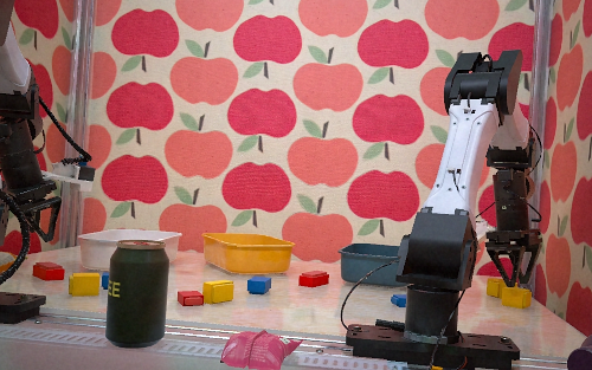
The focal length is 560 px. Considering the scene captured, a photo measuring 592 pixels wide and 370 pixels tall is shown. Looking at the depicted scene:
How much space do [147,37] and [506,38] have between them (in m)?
0.964

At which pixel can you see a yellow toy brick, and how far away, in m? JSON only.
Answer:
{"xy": [520, 297], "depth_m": 0.993}

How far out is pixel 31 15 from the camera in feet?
4.492

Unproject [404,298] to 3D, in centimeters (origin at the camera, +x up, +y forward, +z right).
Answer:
(-19.3, 95.0, 18.4)

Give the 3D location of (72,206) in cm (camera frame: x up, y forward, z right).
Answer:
(-5.8, 156.4, -60.3)

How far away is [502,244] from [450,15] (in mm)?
726

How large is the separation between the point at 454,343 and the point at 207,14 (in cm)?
120.6

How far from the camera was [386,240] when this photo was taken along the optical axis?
4.822 feet

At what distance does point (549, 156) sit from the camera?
4.270 feet

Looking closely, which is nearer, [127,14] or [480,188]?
[480,188]

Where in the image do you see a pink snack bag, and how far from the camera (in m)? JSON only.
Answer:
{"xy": [269, 350], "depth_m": 0.597}

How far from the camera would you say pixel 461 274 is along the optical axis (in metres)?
0.643

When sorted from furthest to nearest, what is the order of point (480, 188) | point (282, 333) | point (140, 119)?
point (140, 119), point (480, 188), point (282, 333)

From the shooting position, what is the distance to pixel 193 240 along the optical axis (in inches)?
60.89

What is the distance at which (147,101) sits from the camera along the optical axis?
157.9 cm

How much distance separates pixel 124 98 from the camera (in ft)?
5.208

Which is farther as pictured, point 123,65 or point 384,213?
point 123,65

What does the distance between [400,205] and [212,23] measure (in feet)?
2.343

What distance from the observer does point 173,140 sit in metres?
1.567

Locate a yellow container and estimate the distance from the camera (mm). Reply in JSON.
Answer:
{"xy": [227, 251], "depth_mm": 1188}

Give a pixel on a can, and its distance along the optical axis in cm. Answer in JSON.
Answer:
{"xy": [135, 316], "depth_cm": 62.9}
